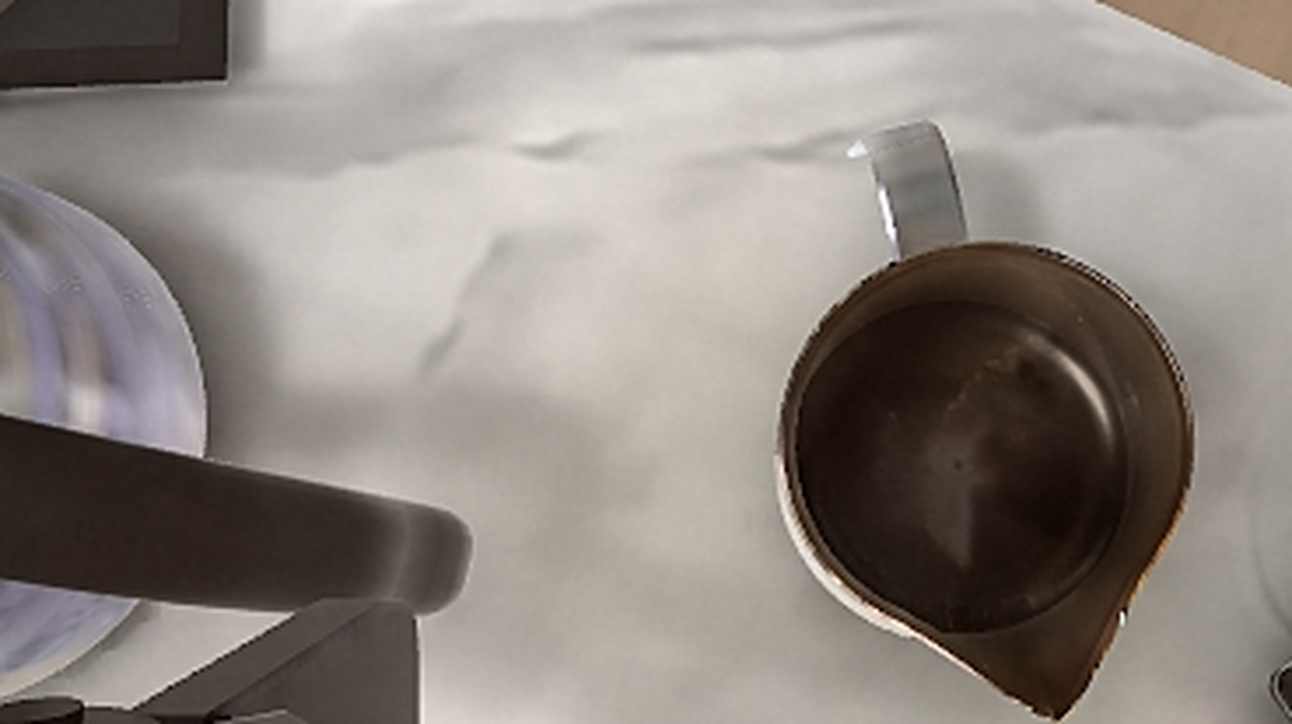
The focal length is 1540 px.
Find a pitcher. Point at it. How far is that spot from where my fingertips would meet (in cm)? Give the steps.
Where the fingertips would meet: at (926, 700), depth ~ 13.5 cm
Pitcher: at (961, 438), depth ~ 33.1 cm
Ahead = object depth - fingertip depth = 33.1 - 13.5 = 19.6 cm
Right of the fingertips ~ 1.4 cm
Down from the fingertips ~ -0.9 cm
Straight-line distance = sqrt(ahead**2 + right**2 + down**2) = sqrt(19.6**2 + 1.4**2 + (-0.9)**2) = 19.7 cm
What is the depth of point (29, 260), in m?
0.291
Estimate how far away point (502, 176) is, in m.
0.346
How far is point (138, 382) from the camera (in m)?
0.308
